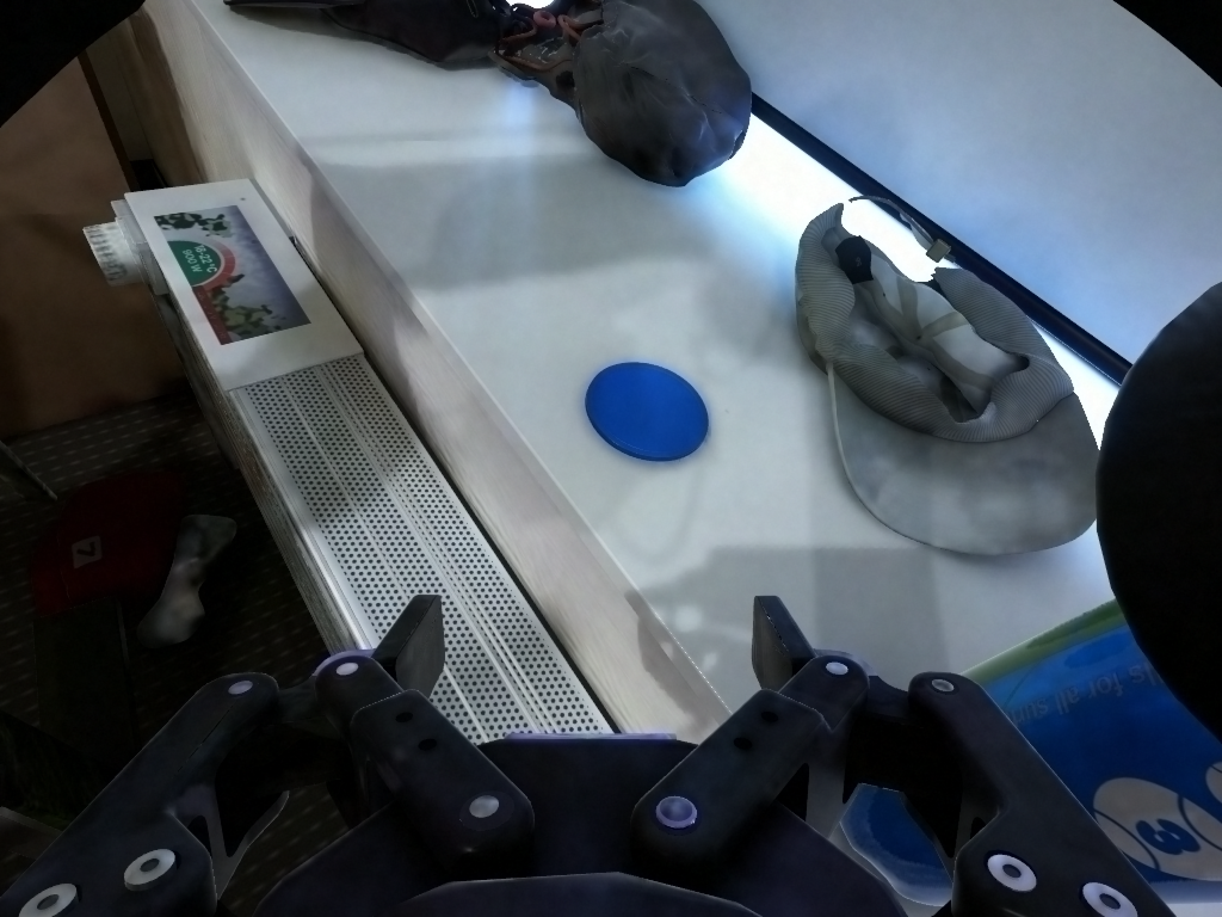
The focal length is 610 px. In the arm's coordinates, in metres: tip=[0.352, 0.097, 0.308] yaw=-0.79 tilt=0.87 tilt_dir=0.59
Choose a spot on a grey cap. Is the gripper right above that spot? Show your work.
Grey cap: at (963, 438)
Where the gripper would land: (508, 778)
Gap right in the image: about 0.261 m
Gap up in the image: about 0.179 m
Image right, in the arm's axes = (cos(yaw), sin(yaw)) = (cos(-0.79), sin(-0.79)) = (0.704, -0.710)
Image up, in the arm's axes = (-sin(yaw), cos(yaw)) = (0.710, 0.704)
Move = gap right * image right + gap up * image up = 0.261 * (0.704, -0.710) + 0.179 * (0.710, 0.704) = (0.311, -0.059) m
Goal = tip + move = (0.352, 0.097) + (0.311, -0.059) = (0.663, 0.038) m
Length of the move = sqrt(0.311^2 + (-0.059)^2) = 0.317 m
Lined up (within 0.02 m)? 0.317 >= 0.02, so no
